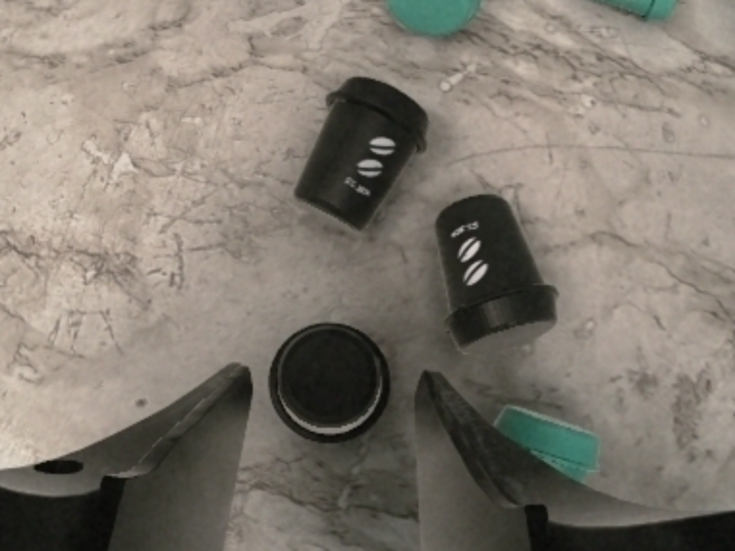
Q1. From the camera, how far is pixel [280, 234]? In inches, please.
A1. 7.7 inches

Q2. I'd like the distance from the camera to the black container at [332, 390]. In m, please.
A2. 0.143 meters

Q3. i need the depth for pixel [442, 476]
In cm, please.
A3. 10.7 centimeters

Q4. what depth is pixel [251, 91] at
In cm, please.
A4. 20.7 centimeters

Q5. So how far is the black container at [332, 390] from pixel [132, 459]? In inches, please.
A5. 2.6 inches

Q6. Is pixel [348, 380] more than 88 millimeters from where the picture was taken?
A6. Yes

